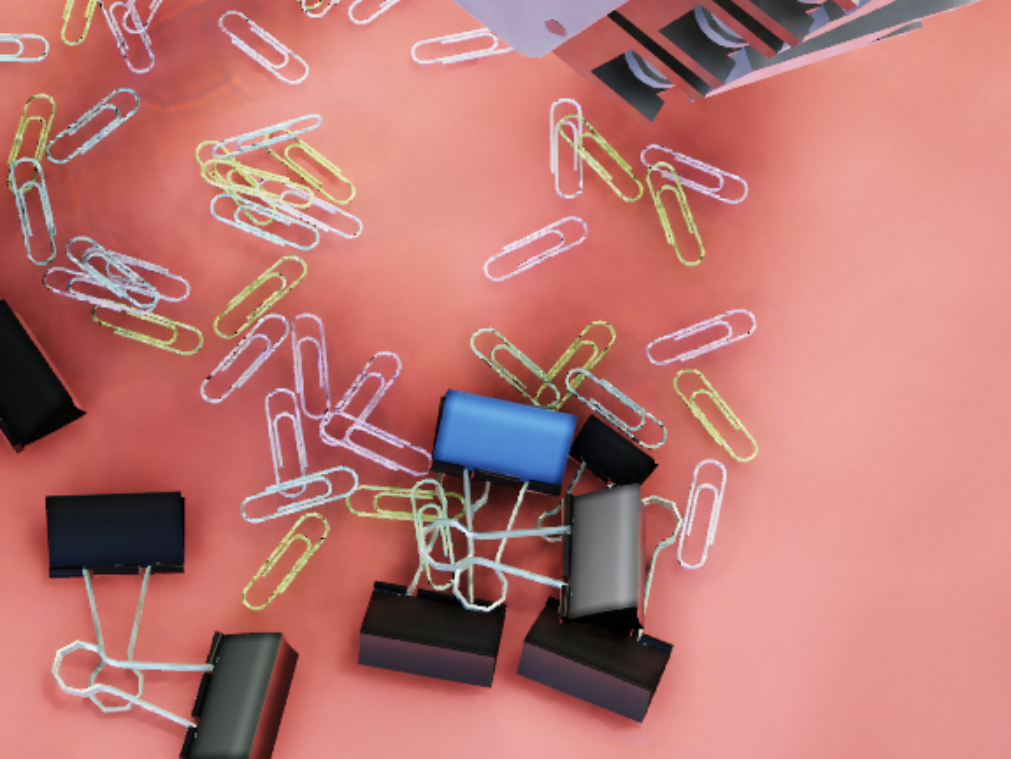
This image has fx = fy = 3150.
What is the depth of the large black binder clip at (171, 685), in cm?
68.4
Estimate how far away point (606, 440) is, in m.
0.712
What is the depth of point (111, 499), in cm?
69.7
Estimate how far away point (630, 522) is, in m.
0.695
